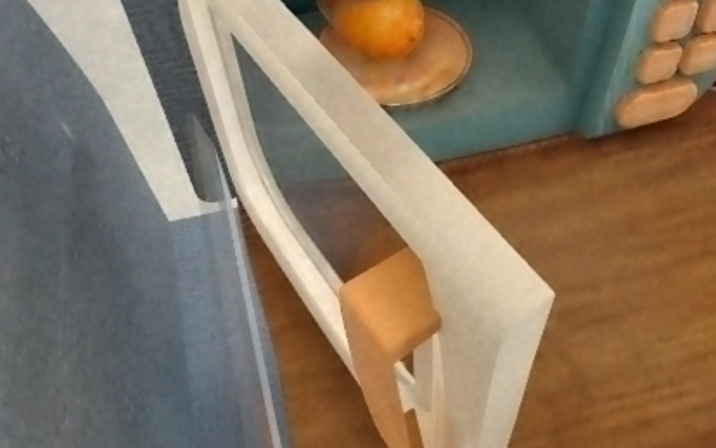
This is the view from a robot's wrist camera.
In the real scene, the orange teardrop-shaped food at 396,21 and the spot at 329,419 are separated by 16.6 centimetres, point to point.
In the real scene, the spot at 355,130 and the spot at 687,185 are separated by 23.0 centimetres, point to point.
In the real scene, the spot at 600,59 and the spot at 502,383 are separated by 21.0 centimetres, point to point.
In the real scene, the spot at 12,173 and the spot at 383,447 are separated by 21.0 centimetres, point to point.
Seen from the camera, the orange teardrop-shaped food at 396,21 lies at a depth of 30.5 centimetres.
